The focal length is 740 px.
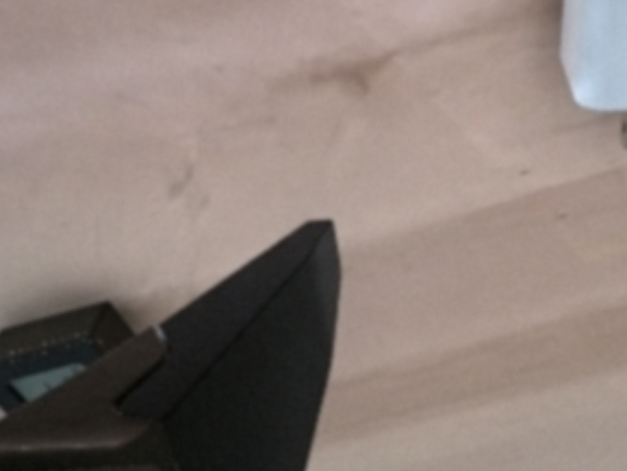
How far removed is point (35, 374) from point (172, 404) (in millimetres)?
144

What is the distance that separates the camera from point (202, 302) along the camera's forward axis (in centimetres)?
8.8

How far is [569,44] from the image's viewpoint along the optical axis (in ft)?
0.429

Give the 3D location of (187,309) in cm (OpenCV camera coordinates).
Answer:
(-1.2, 0.7, 8.7)

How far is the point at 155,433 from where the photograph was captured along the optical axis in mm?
65

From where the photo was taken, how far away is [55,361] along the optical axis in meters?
0.199

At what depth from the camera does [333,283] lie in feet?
0.357

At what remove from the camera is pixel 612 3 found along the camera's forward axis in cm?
11.2

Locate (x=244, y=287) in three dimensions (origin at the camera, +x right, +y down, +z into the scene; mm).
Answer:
(-7, 5, 90)

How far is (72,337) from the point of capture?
0.642 ft

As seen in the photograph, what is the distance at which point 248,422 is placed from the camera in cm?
8.2

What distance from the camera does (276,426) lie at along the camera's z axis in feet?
0.290

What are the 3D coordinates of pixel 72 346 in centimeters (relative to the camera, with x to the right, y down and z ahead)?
(-5.2, 2.4, 19.5)
